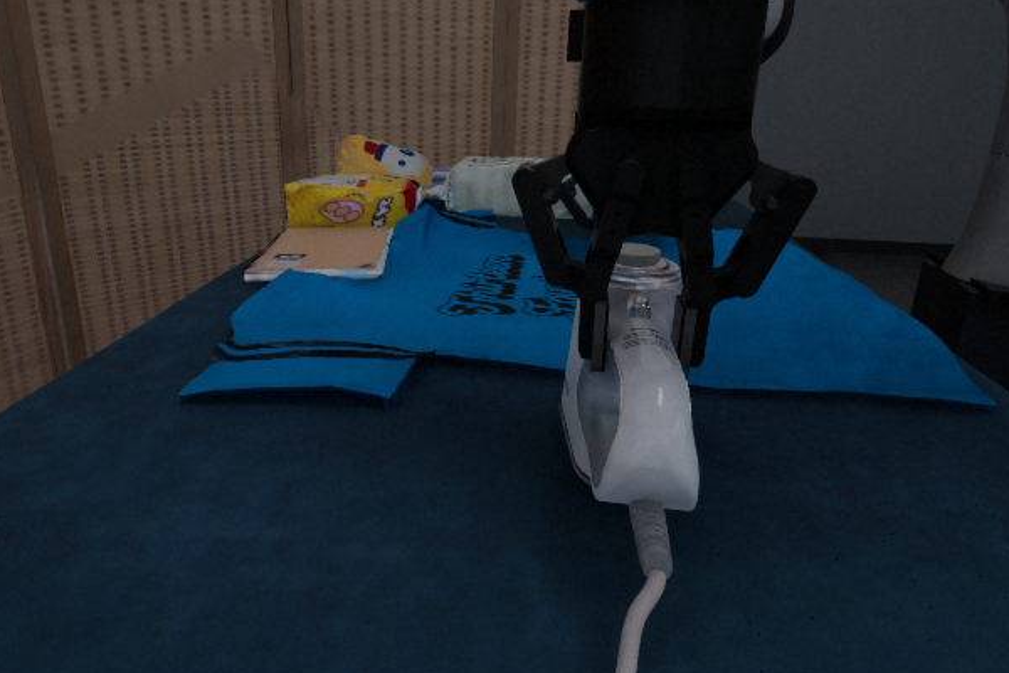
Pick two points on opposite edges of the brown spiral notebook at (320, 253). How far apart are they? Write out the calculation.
Physical size ≈ 15.1 cm
Endpoints: (259, 254), (388, 252)
Size in the image = sqrt((388 - 259)^2 + (254 - 252)^2) = 129 px
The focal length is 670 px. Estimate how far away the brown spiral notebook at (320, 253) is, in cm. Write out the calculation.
Distance = focal length * physical size / size in the image = 670 * 15.1 / 129 = 78.4 cm
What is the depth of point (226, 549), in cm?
32.8
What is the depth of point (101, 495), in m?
0.368
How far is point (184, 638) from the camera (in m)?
0.276
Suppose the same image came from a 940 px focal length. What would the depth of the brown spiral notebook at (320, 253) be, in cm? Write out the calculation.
Distance = focal length * physical size / size in the image = 940 * 15.1 / 129 = 110.0 cm
